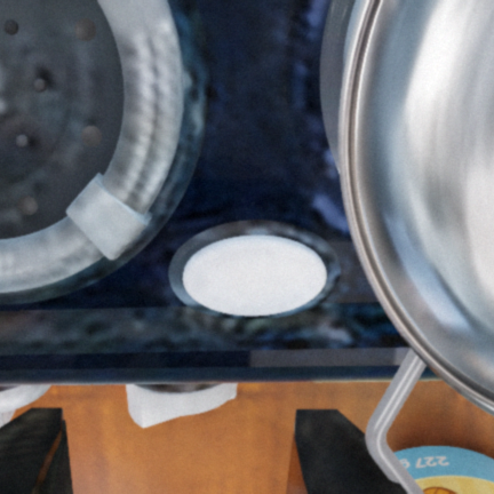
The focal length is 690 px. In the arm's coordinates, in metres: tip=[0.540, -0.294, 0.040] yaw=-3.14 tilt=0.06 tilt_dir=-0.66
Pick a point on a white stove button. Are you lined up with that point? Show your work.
White stove button: at (229, 281)
Spot straight below the gripper: (188, 384)
Error right in the picture ≈ 0.009 m
Error up in the picture ≈ 0.030 m
Picture right, in the arm's axes = (cos(yaw), sin(yaw)) = (cos(-3.14), sin(-3.14)) = (-1.000, -0.002)
Picture up, in the arm's axes = (-sin(yaw), cos(yaw)) = (0.002, -1.000)
Move = error right × picture right + error up × picture up = 0.009 × (-1.000, -0.002) + 0.030 × (0.002, -1.000) = (-0.009, -0.030) m
Goal = tip + move = (0.540, -0.294) + (-0.009, -0.030) = (0.531, -0.324) m
Length of the move = √((-0.009)² + (-0.030)²) = 0.031 m
Lined up (within 0.02 m)? 0.031 ≥ 0.02, so no
